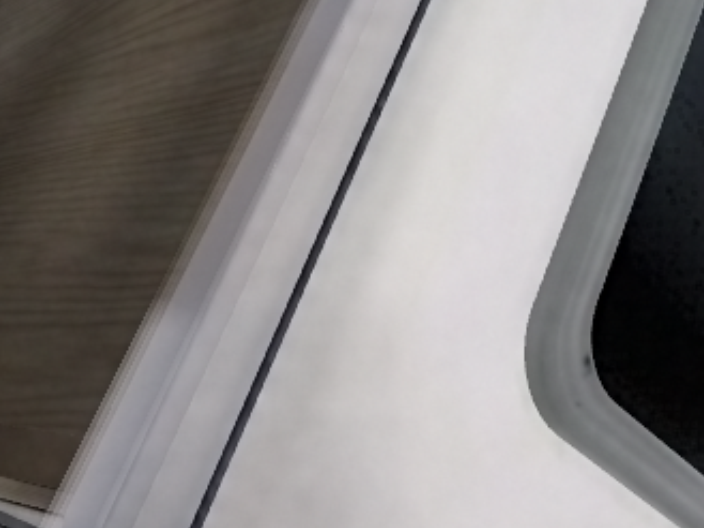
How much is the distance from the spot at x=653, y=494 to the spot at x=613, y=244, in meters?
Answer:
A string stretched from the spot at x=653, y=494 to the spot at x=613, y=244 would measure 0.041 meters.
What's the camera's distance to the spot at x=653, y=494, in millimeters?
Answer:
The spot at x=653, y=494 appears at a camera distance of 167 millimeters.
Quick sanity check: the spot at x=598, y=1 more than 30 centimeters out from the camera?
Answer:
No.
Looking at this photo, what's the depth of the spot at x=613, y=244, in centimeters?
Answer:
From the viewpoint of this photo, the spot at x=613, y=244 is 16.1 centimeters away.
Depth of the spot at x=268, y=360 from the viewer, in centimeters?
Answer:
The spot at x=268, y=360 has a depth from the camera of 10.3 centimeters.
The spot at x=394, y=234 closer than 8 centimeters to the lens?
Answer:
No.
